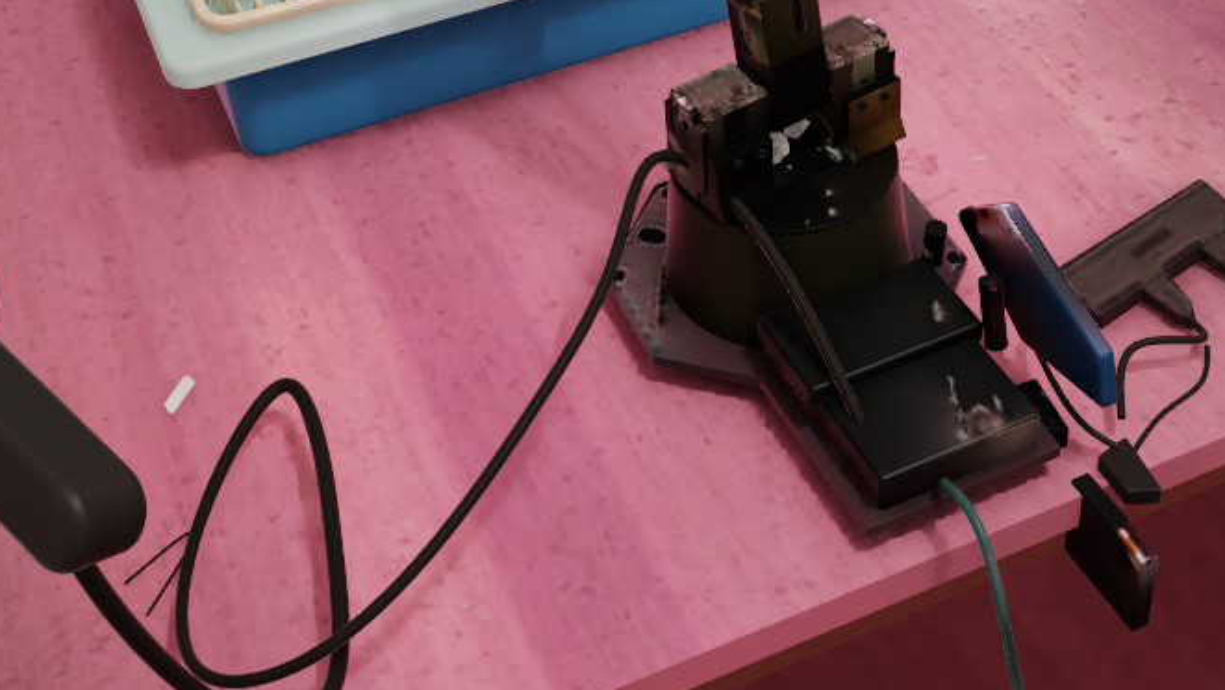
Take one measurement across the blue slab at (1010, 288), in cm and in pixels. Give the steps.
Physical size ≈ 9.2 cm
Edge pixels: (960, 211), (1072, 383)
Apparent size = √((1072 - 960)² + (383 - 211)²) = 205 px
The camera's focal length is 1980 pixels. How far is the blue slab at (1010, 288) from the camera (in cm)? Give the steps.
Depth = focal length · physical size / apparent size = 1980 · 9.2 / 205 = 88.9 cm
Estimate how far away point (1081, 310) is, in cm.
80.6
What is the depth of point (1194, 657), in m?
1.637
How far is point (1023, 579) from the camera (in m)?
1.706
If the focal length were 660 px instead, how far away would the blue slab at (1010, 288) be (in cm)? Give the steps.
Depth = focal length · physical size / apparent size = 660 · 9.2 / 205 = 29.6 cm
